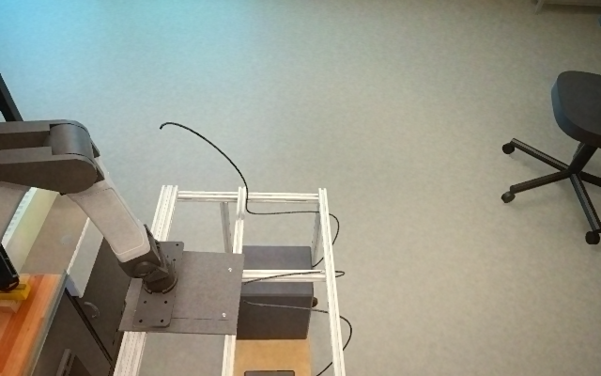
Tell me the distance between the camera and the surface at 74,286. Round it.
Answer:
~3 feet
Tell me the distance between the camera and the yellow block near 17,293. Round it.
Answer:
~3 feet
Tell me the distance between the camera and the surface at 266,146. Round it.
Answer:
~7 feet
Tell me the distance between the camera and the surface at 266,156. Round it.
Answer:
~7 feet
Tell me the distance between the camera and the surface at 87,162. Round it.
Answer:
~2 feet
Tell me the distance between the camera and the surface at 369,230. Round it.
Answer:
~6 feet
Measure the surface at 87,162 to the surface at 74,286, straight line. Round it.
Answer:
~2 feet
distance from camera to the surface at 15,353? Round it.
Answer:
~3 feet
